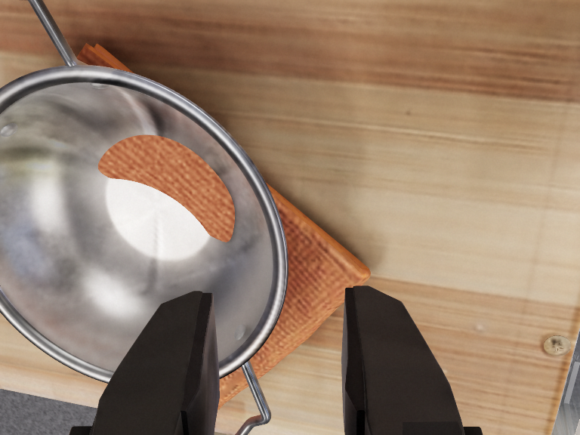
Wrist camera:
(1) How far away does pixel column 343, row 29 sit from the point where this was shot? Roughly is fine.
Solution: It's roughly 18 cm from the lens.
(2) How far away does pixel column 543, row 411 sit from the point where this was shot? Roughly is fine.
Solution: It's roughly 22 cm from the lens.
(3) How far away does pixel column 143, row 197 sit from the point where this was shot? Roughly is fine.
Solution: It's roughly 21 cm from the lens.
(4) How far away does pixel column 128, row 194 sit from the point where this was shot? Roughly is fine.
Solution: It's roughly 21 cm from the lens.
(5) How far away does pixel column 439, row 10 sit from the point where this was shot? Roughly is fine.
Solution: It's roughly 17 cm from the lens.
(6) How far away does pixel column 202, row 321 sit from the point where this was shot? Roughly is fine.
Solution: It's roughly 14 cm from the lens.
